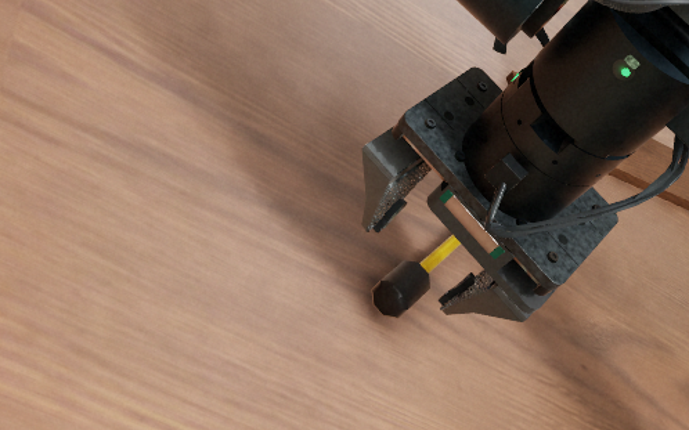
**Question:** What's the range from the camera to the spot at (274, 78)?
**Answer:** 0.581 m

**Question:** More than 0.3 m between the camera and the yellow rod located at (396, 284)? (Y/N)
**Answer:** Y

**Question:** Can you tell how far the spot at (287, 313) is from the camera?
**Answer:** 0.459 m

